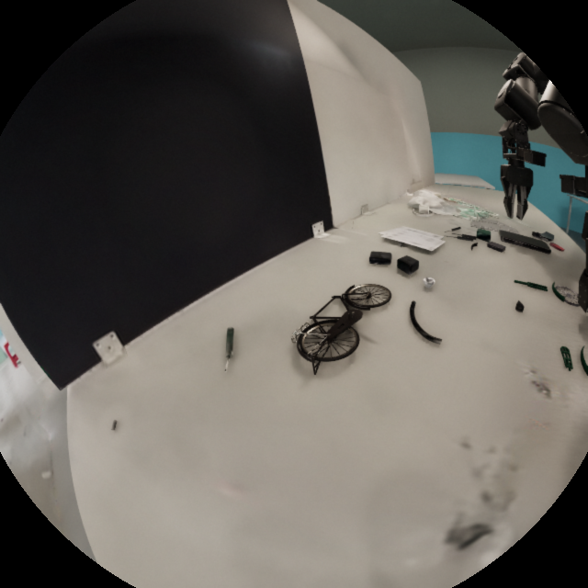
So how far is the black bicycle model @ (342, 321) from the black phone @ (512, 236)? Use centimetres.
around 55.9 cm
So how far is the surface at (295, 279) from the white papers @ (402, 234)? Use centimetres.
around 31.4 cm
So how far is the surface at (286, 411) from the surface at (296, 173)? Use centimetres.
around 53.1 cm
